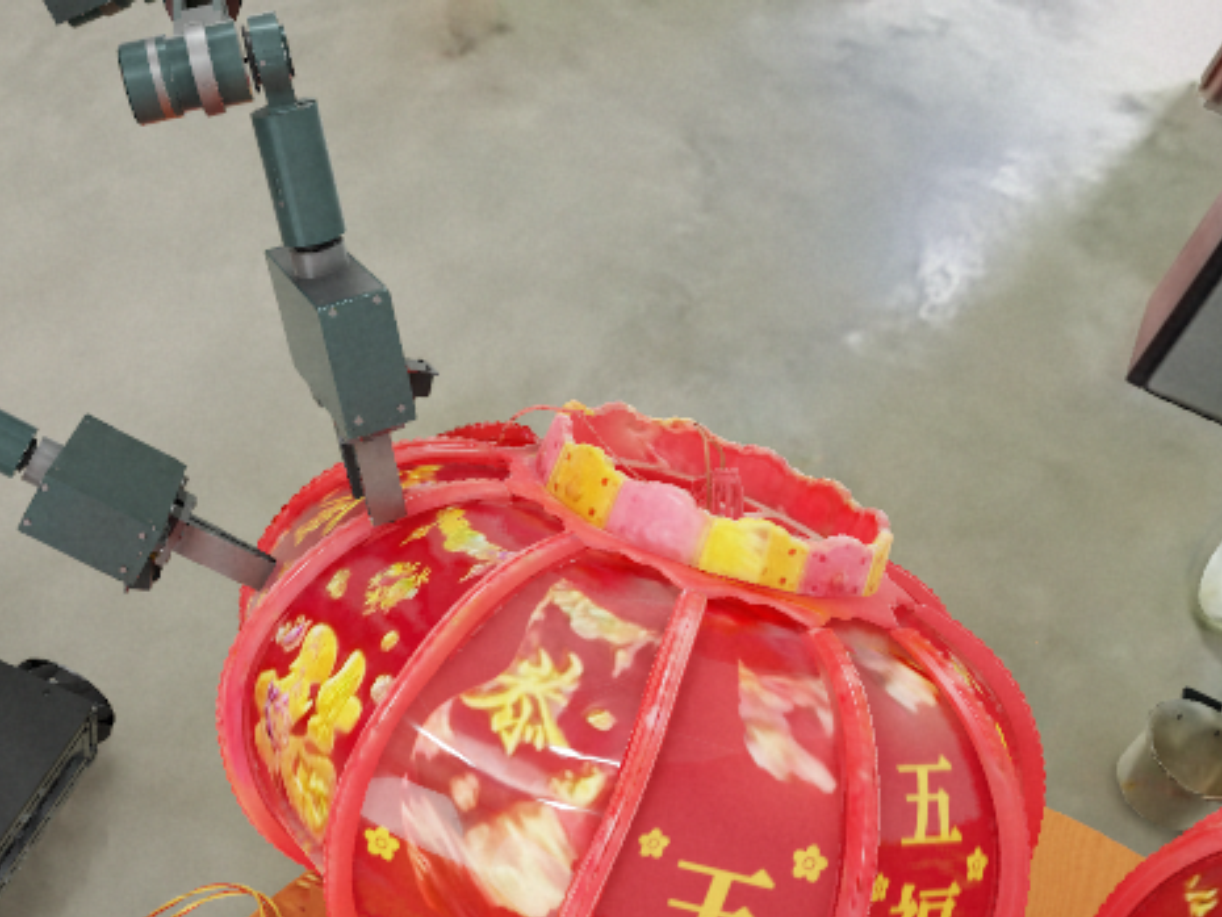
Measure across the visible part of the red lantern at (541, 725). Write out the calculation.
Physical size ≈ 58.2 cm
Edge pixels: (216, 725), (1035, 725)
Size in pixels = 1035 − 216 = 819 px
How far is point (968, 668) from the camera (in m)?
1.03
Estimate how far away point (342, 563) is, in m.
0.96
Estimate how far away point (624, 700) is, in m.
0.86
